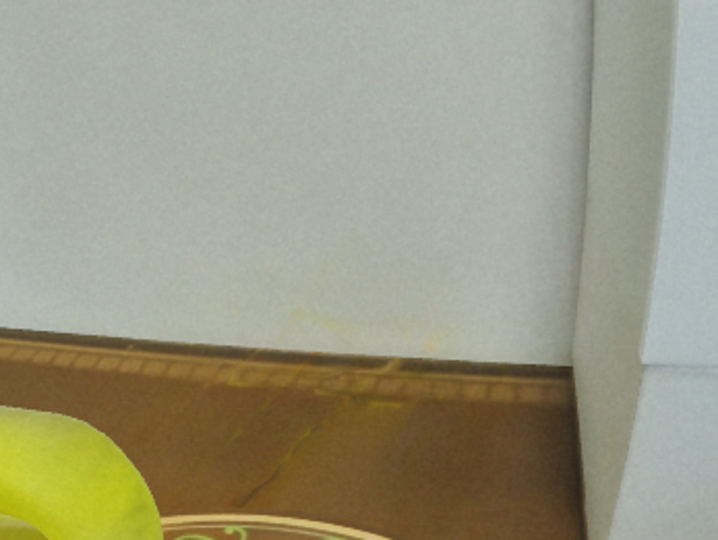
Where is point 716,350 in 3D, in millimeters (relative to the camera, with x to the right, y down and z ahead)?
(160, 35, 330)

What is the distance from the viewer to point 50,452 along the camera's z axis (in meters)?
0.175

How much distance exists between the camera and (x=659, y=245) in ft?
1.055

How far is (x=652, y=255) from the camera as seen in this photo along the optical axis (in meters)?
0.334

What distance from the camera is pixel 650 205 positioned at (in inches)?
13.44

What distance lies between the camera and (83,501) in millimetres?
171

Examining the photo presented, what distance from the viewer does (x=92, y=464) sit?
7.05 inches

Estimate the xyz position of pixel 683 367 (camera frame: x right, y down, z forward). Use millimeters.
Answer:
(147, 43, 338)

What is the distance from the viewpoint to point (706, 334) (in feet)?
1.074

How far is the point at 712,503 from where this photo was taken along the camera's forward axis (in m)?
0.365

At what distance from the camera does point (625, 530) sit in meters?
0.380
